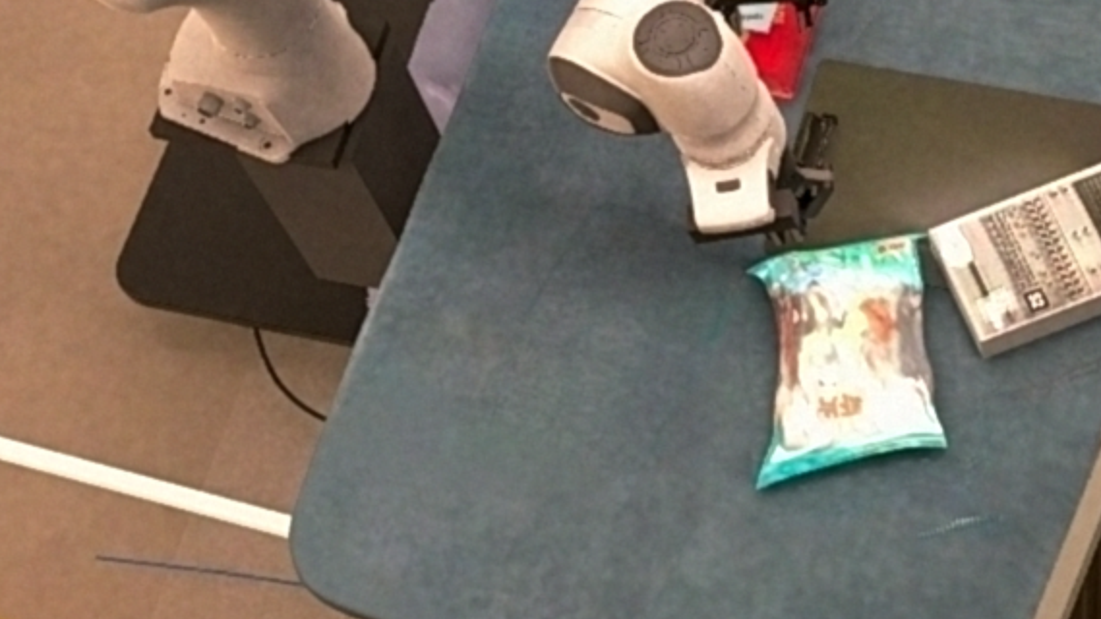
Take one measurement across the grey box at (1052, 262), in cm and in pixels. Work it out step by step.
Actual size ≈ 12.8 cm
Edge pixels: (1026, 193), (1076, 322)
Size in pixels = √((1076 − 1026)² + (322 − 193)²) = 138 px
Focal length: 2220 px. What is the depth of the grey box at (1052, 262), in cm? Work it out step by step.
Depth = focal length × actual size ÷ size in pixels = 2220 × 12.8 ÷ 138 = 205.9 cm
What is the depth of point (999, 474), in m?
1.97
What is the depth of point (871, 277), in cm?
204.9
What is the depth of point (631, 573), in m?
1.97
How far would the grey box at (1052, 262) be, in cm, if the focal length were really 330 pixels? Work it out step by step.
Depth = focal length × actual size ÷ size in pixels = 330 × 12.8 ÷ 138 = 30.6 cm
